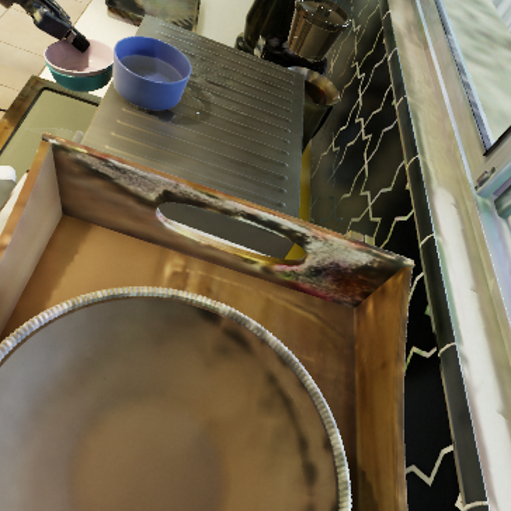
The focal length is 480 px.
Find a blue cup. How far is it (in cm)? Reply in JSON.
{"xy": [159, 77], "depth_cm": 68.3}
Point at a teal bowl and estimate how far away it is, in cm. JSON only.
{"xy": [83, 82], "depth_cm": 78.9}
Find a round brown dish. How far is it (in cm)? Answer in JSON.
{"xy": [83, 475], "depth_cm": 32.1}
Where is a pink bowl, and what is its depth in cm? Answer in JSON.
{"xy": [75, 61], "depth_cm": 85.3}
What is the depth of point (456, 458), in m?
0.43
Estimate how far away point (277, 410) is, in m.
0.36
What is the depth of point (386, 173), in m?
0.74
